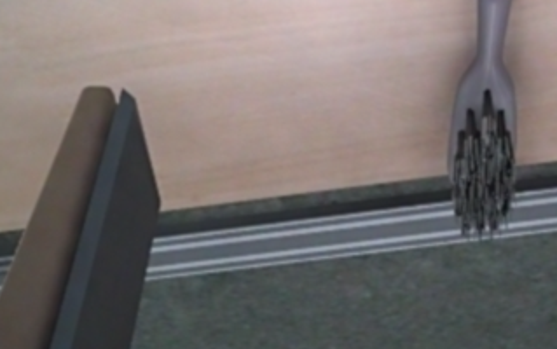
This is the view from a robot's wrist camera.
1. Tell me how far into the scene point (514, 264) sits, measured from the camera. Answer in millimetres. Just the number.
1296
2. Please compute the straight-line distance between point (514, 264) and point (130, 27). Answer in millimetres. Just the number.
1161
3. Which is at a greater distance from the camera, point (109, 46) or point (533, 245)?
point (533, 245)
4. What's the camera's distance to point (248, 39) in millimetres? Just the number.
191
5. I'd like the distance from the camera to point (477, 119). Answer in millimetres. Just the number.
192
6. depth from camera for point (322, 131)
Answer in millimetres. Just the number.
210
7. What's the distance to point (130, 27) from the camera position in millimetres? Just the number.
191
